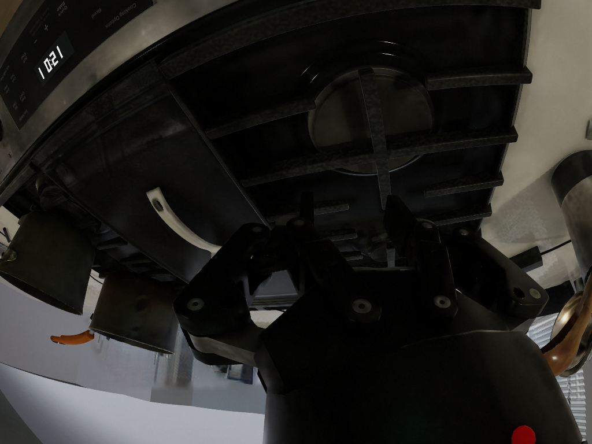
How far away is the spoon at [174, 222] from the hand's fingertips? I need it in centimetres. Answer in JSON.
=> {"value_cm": 19.2}
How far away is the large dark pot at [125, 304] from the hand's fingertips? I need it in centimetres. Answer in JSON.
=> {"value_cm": 43.8}
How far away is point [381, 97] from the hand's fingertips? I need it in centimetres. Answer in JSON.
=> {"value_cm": 10.2}
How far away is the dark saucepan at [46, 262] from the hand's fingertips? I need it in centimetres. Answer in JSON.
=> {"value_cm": 38.9}
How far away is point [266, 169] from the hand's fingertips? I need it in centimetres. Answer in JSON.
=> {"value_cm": 9.8}
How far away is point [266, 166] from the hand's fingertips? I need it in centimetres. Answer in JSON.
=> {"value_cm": 10.1}
